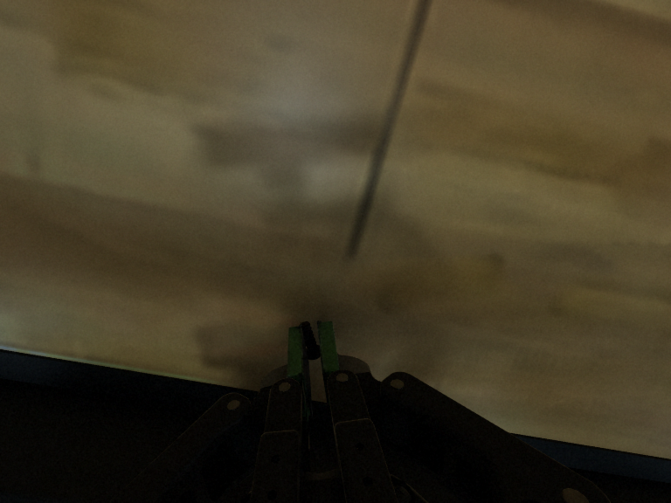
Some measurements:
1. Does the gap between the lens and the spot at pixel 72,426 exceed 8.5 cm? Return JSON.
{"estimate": true}
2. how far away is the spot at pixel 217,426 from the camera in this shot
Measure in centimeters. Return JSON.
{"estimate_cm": 9.6}
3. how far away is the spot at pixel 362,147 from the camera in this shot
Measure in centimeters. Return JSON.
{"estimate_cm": 14.1}
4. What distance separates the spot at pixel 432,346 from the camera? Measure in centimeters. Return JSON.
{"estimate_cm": 18.4}
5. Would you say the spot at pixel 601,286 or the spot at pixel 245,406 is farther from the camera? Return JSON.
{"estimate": "spot at pixel 601,286"}
